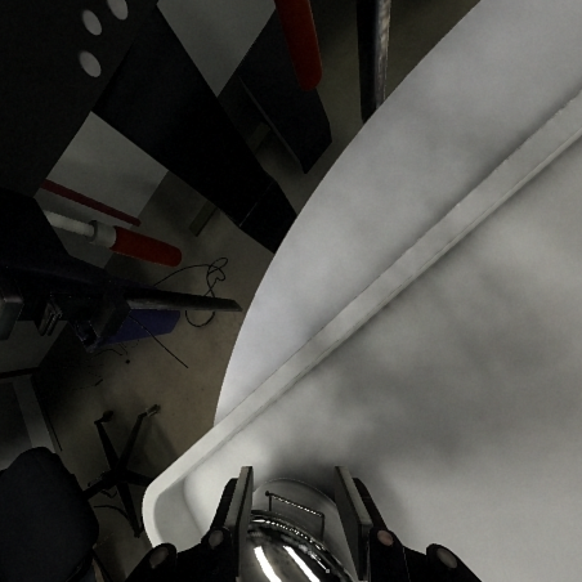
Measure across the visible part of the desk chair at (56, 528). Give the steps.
True size ≈ 60.9 cm
Endpoints: (21, 453), (81, 579)
Size in pixels = sqrt((81 - 21)^2 + (579 - 453)^2) = 140 px
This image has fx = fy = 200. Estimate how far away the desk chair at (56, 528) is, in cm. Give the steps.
Depth = focal length * true size / size in pixels = 200 * 60.9 / 140 = 87.0 cm
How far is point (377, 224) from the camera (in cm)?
13.1
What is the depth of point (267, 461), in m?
0.152
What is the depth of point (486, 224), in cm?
11.0
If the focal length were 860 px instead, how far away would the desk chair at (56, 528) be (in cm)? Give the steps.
Depth = focal length * true size / size in pixels = 860 * 60.9 / 140 = 374.1 cm
